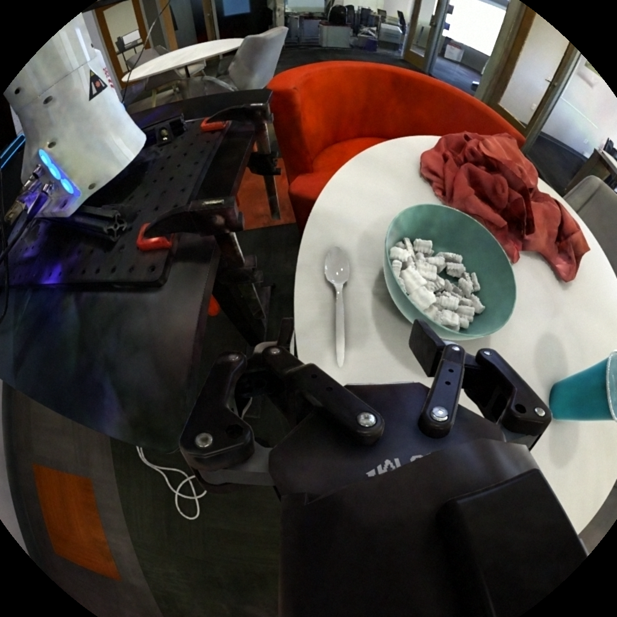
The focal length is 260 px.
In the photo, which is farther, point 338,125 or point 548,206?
point 338,125

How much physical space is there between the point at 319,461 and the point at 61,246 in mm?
379

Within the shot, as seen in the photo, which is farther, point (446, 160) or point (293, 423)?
point (446, 160)

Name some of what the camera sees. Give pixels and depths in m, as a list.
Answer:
- crumpled cloth (491,173): 0.300 m
- white spoon (334,265): 0.310 m

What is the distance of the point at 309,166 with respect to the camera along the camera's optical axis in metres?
0.826

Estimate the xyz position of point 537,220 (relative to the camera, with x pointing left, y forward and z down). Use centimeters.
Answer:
(-39.9, 30.5, -15.4)

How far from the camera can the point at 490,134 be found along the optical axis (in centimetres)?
64.7

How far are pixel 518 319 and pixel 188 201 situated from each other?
45.8 centimetres

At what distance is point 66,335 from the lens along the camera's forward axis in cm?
18.8

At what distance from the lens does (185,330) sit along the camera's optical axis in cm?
19.5

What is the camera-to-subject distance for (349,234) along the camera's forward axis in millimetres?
334

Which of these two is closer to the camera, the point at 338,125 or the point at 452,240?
the point at 452,240

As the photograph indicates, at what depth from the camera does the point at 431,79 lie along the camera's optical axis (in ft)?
2.227

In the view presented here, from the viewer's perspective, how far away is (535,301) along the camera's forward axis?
0.993ft

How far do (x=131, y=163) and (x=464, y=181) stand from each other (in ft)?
1.649

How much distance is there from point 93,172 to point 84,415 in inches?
9.99

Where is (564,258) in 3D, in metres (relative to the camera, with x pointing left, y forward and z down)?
(-0.478, 0.303, -0.094)

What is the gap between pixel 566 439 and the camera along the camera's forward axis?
215 millimetres
